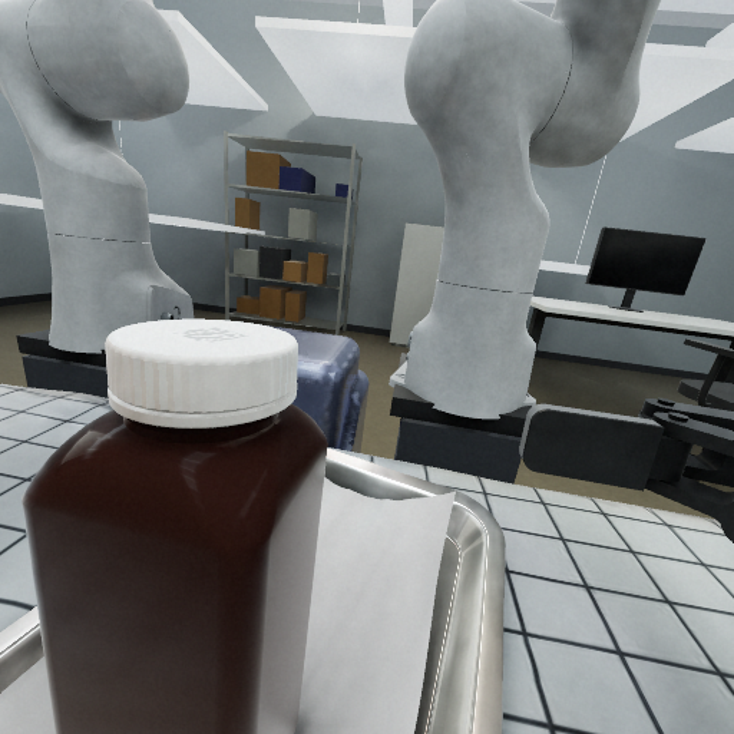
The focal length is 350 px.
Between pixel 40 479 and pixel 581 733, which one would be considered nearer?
pixel 40 479

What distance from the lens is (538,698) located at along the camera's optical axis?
0.157 m

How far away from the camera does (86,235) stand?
1.389 feet

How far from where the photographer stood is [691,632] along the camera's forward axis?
0.195 metres

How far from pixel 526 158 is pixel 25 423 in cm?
51.4

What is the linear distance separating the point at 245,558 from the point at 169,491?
1.8 centimetres

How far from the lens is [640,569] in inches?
9.22

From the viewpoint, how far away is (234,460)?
0.070m

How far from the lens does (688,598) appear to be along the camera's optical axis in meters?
0.217

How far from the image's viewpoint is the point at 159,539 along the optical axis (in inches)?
2.52

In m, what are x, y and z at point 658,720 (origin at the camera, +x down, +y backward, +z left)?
(0.154, -0.154, -0.127)

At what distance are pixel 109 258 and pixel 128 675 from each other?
1.629 feet

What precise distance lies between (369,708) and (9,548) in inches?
8.35

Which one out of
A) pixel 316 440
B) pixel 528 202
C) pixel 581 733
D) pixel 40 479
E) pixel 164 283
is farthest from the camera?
pixel 164 283

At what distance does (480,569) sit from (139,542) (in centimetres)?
18.8

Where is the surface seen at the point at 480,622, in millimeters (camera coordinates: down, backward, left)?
(120, -167, -54)

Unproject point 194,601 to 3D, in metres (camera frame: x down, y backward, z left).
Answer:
(0.044, -0.066, 0.032)

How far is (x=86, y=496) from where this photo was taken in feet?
0.216

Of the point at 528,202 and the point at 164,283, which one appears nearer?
the point at 528,202

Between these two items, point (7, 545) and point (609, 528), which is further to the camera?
point (609, 528)

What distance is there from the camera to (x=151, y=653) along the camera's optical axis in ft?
0.235

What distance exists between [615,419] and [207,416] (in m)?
0.117

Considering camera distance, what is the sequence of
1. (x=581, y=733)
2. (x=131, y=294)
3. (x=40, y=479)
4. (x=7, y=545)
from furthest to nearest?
1. (x=131, y=294)
2. (x=7, y=545)
3. (x=581, y=733)
4. (x=40, y=479)
